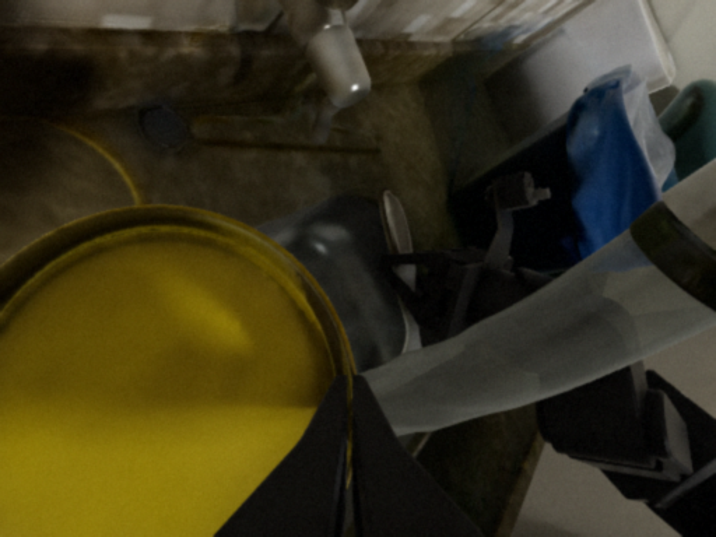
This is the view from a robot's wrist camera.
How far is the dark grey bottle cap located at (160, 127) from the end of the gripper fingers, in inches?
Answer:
Approx. 10.3 in
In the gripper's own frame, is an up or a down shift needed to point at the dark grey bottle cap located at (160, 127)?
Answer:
Up
